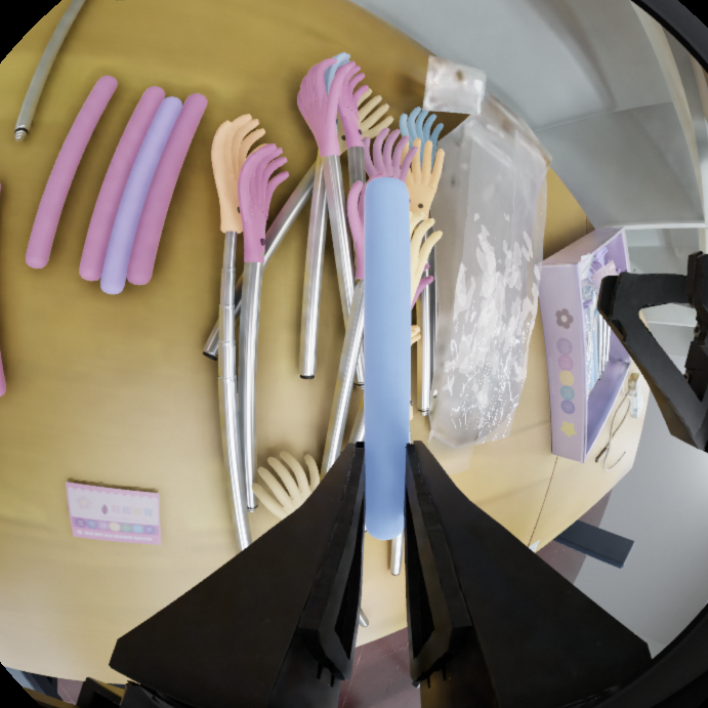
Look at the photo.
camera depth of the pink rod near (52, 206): 0.096m
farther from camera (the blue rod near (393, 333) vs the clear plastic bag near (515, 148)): the clear plastic bag
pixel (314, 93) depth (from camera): 0.135m
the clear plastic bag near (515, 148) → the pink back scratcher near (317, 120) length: 0.187m
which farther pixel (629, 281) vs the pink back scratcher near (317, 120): the pink back scratcher near (317, 120)
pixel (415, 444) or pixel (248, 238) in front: pixel (415, 444)
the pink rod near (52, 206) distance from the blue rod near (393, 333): 0.166m
